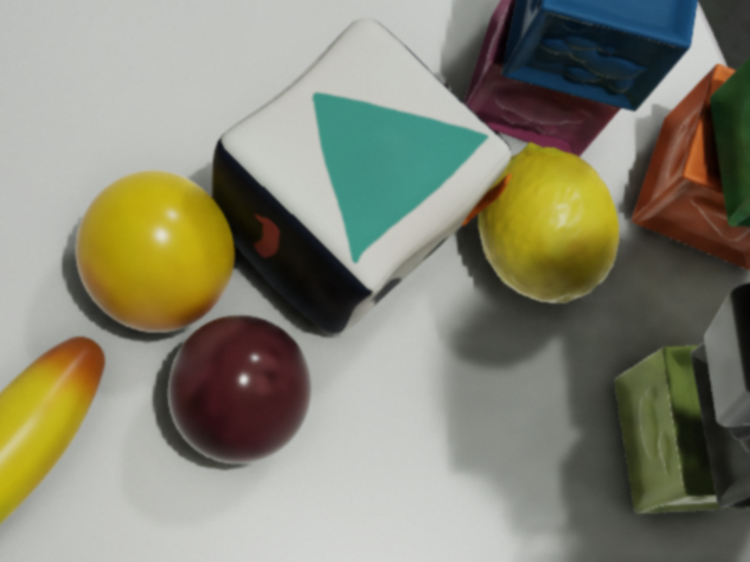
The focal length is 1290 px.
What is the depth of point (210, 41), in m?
0.555
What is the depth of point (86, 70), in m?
0.545
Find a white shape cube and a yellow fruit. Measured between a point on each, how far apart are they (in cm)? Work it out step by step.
White shape cube: pixel (347, 210), depth ≈ 44.8 cm
Yellow fruit: pixel (576, 216), depth ≈ 48.5 cm
Difference across the image ≈ 8.8 cm
Depth difference = 48.5 - 44.8 = 3.7 cm
Distance = sqrt(difference across the image^2 + depth difference^2) = sqrt(8.8^2 + 3.7^2) = 9.5 cm
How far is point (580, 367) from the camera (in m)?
0.521
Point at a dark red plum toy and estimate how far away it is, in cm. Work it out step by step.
Pixel: (263, 398)
Opposite edges: (240, 314), (240, 463)
Size in the image = 463 - 314 = 149 px
Actual size ≈ 5.4 cm
Depth = focal length * actual size / size in the image = 1290 * 5.4 / 149 = 46.8 cm
